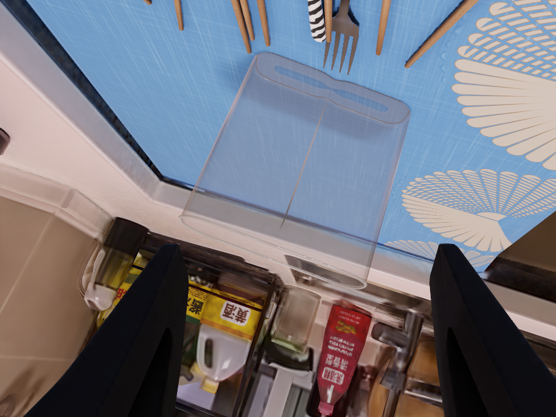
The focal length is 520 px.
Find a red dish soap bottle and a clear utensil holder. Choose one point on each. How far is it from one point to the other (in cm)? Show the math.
Red dish soap bottle: at (340, 337), depth ≈ 120.4 cm
Clear utensil holder: at (322, 221), depth ≈ 37.1 cm
Offset across the image ≈ 41.5 cm
Depth offset = 120.4 - 37.1 = 83.3 cm
Straight-line distance = sqrt(offset across the image^2 + depth offset^2) = sqrt(41.5^2 + 83.3^2) = 93.1 cm
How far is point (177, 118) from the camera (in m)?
0.624
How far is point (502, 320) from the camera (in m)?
0.081
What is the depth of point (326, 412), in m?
1.160
